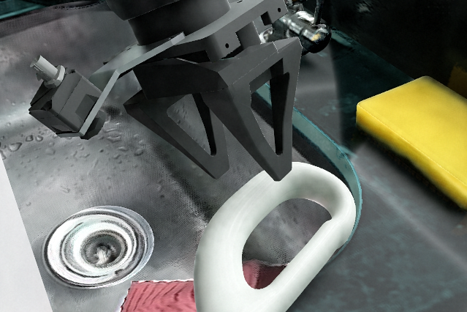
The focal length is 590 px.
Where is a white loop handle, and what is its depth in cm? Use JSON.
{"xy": [248, 306], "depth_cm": 29.9}
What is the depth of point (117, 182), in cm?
64.1
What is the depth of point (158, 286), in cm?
51.8
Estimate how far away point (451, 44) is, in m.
0.45
